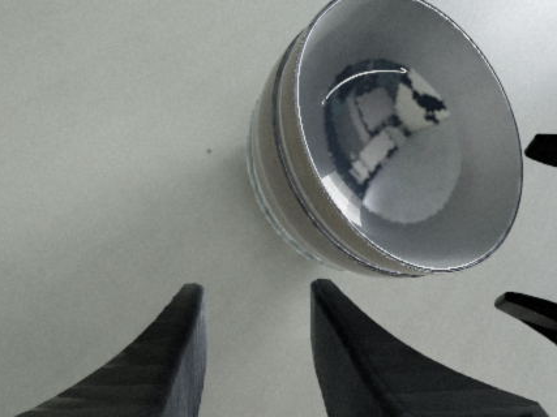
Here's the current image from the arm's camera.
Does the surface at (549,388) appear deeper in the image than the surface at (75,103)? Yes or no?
Yes
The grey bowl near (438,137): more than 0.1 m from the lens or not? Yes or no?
Yes
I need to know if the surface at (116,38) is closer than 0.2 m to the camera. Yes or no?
No
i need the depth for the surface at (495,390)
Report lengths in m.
0.071
